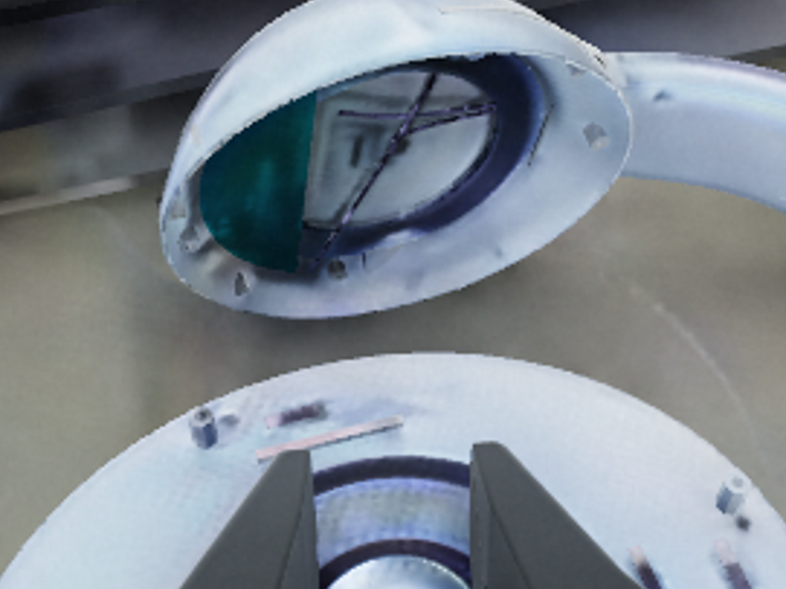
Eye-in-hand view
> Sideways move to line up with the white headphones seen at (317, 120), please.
1.0 cm to the left
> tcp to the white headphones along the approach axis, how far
11.4 cm
